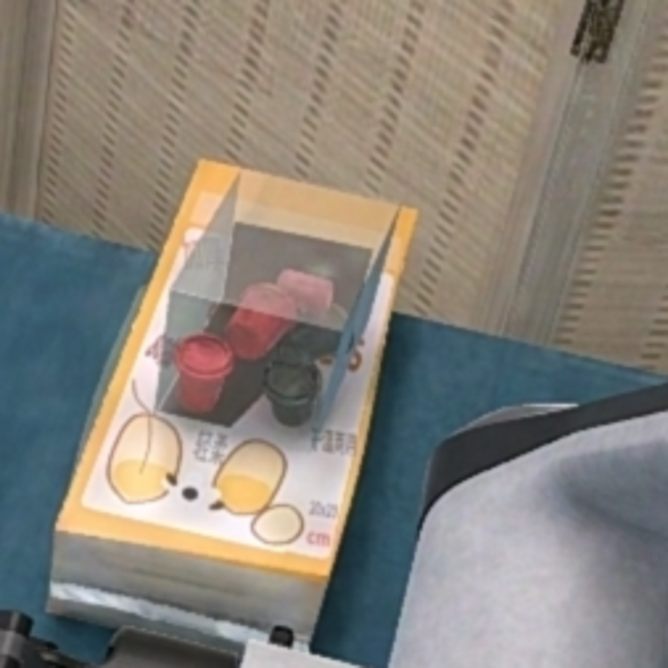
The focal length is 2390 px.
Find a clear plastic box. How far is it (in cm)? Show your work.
Pixel: (257, 326)
Endpoints: (232, 435), (304, 179)
Size in pixels = sqrt((304 - 232)**2 + (435 - 179)**2) = 266 px
Real size ~ 12.9 cm
Depth = focal length * real size / size in pixels = 2390 * 12.9 / 266 = 115.9 cm
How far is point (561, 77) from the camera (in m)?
1.452
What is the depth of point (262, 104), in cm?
169.3
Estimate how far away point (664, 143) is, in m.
1.487
